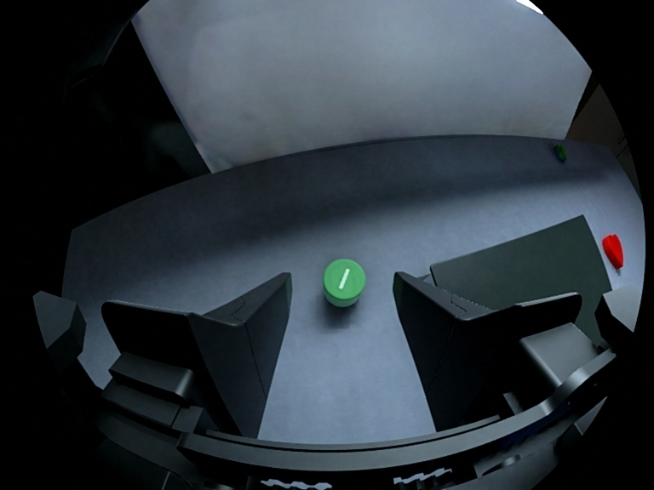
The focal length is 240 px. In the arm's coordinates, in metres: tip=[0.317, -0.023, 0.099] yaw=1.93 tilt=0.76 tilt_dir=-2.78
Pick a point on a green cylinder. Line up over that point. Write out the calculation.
Green cylinder: pixel (336, 283)
Going straight down, the gripper lands at: (338, 307)
Gap right in the picture ≈ -0.002 m
Gap up in the picture ≈ 0.010 m
Picture right, in the arm's axes = (cos(yaw), sin(yaw)) = (cos(1.93), sin(1.93)) = (-0.352, 0.936)
Picture up, in the arm's axes = (-sin(yaw), cos(yaw)) = (-0.936, -0.352)
Move = gap right · picture right + gap up · picture up = -0.002 · (-0.352, 0.936) + 0.010 · (-0.936, -0.352) = (-0.009, -0.005) m
Goal = tip + move = (0.317, -0.023) + (-0.009, -0.005) = (0.308, -0.028) m
Length of the move = √((-0.009)² + (-0.005)²) = 0.010 m
Lined up to begin with (within 0.02 m)? 0.010 < 0.02, so yes
